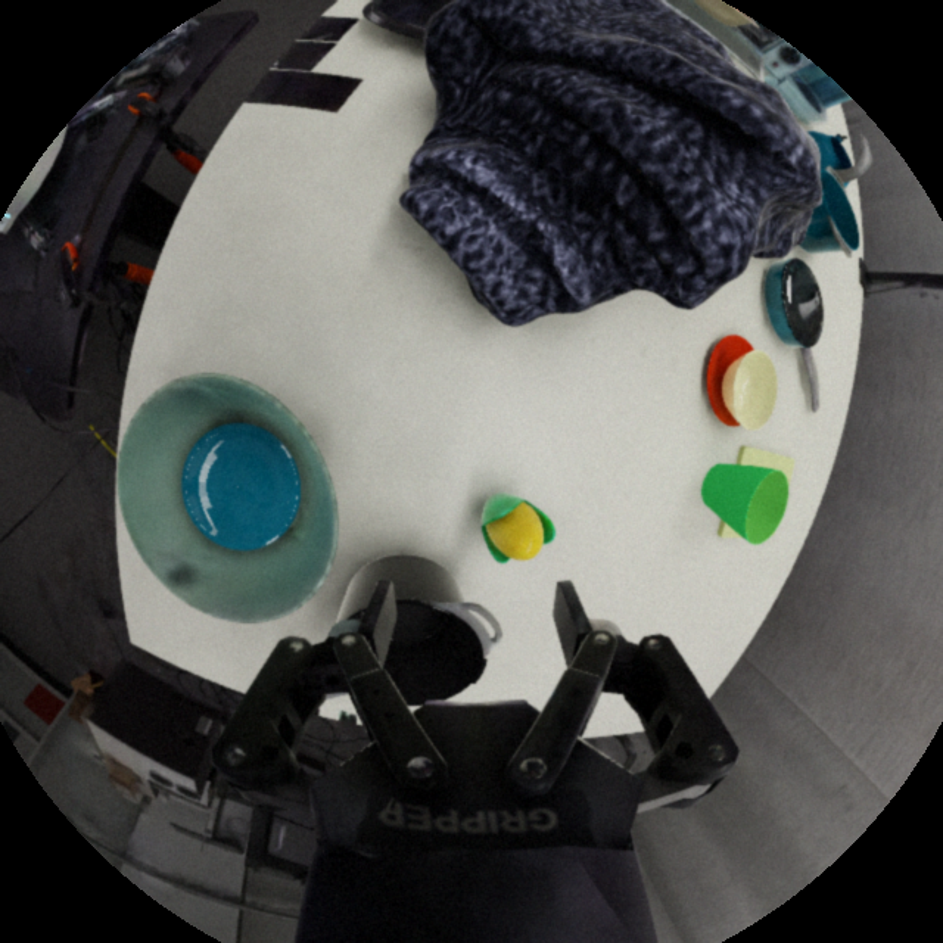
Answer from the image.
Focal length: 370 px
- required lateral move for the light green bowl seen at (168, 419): left
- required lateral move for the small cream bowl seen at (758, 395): right
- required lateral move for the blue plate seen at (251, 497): left
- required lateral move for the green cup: right
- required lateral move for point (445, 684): left
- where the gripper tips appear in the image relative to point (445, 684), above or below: above
